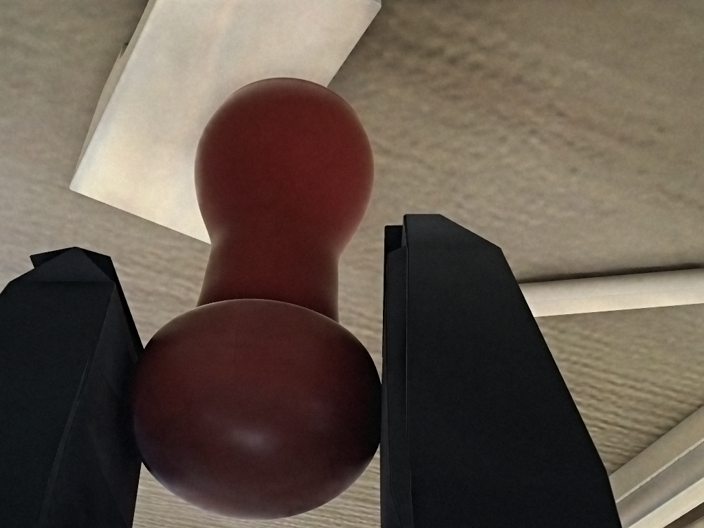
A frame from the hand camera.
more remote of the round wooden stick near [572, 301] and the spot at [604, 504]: the round wooden stick near [572, 301]
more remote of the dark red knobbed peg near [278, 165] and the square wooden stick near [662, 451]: the square wooden stick
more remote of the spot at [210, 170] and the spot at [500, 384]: the spot at [210, 170]
